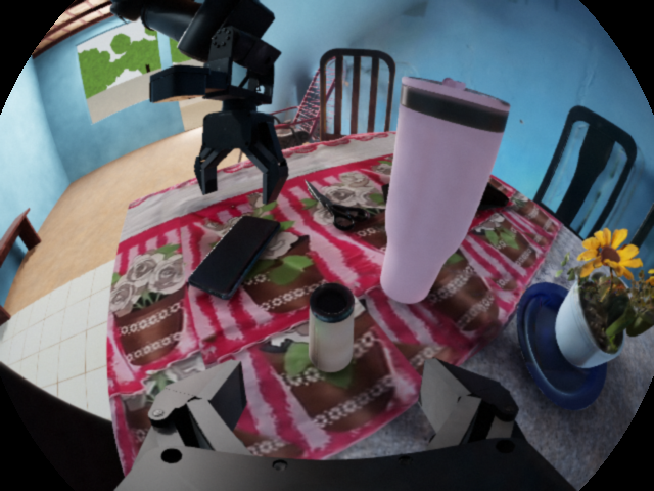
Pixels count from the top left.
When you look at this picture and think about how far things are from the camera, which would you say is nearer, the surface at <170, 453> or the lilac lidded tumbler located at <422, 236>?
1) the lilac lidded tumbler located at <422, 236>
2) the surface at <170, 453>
2
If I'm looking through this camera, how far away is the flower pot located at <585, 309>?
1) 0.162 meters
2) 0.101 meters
1
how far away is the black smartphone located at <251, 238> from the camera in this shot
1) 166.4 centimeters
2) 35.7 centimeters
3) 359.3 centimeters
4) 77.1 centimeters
2
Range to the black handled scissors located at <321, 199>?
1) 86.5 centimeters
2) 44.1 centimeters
2
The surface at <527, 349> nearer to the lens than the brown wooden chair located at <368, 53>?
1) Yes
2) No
1
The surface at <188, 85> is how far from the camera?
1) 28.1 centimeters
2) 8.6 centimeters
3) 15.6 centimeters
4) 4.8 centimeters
3
